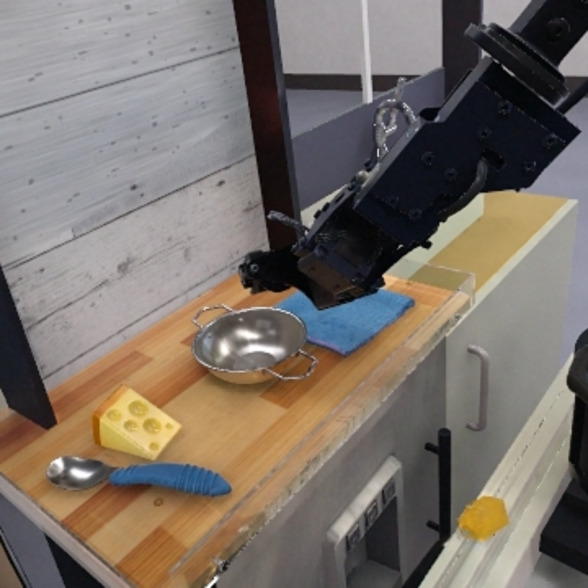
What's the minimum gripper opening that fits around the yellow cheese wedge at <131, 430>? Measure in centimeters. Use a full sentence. The yellow cheese wedge at <131, 430> has a width of 5.7 cm.
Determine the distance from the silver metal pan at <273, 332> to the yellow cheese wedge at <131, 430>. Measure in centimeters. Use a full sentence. The vector from the silver metal pan at <273, 332> to the yellow cheese wedge at <131, 430> has a length of 15.7 cm.
